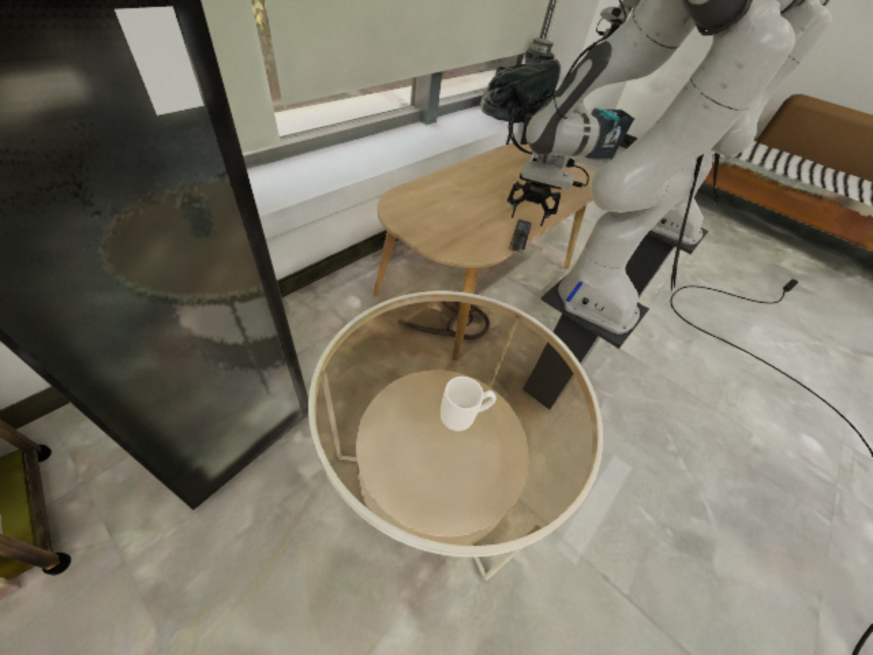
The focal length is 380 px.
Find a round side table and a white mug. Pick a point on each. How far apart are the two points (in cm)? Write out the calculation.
Round side table: at (497, 457), depth ≈ 71.6 cm
White mug: at (456, 408), depth ≈ 67.5 cm
Gap across the image ≈ 12.8 cm
Depth gap = 71.6 − 67.5 = 4.1 cm
Distance = √(gap across the image² + depth gap²) = √(12.8² + 4.1²) = 13.4 cm
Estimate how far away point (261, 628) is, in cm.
85.1
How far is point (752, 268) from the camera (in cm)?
209.6
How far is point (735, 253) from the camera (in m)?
2.181
